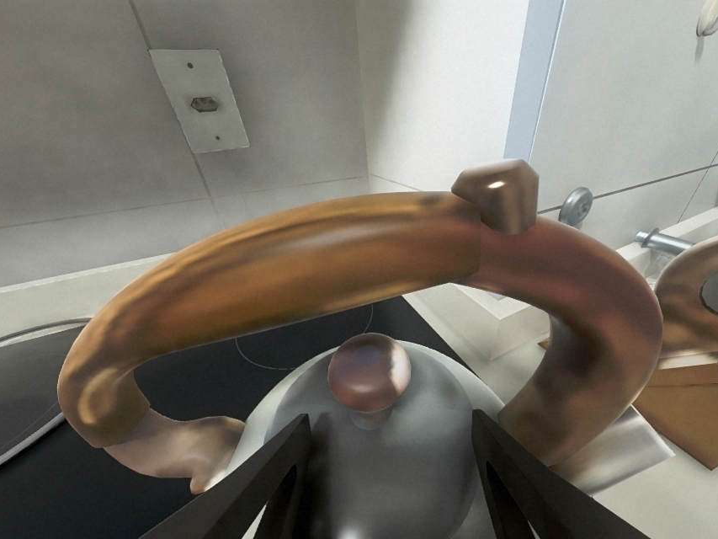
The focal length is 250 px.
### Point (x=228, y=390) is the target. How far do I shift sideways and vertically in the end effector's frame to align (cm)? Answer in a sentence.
To center point (x=228, y=390) on the tool axis, the gripper moves 16.7 centimetres to the left and 10.9 centimetres down.

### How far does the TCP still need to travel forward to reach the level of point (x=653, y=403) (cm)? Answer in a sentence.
Point (x=653, y=403) lies ahead of the gripper tips, along the gripper axis, by 10.5 centimetres.

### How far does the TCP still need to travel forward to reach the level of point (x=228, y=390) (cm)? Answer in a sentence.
Point (x=228, y=390) lies ahead of the gripper tips, along the gripper axis, by 14.2 centimetres.

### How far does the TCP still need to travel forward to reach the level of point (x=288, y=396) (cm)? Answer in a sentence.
Point (x=288, y=396) lies ahead of the gripper tips, along the gripper axis, by 2.1 centimetres.

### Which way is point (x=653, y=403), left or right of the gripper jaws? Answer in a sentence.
To reach point (x=653, y=403), the hand has to go right.

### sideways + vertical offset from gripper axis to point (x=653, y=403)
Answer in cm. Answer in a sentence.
The in-plane displacement from the gripper axis to point (x=653, y=403) amounts to 22.0 centimetres to the right and 8.4 centimetres down.

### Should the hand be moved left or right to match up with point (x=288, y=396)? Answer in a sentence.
For alignment with point (x=288, y=396), the direction of travel is left.

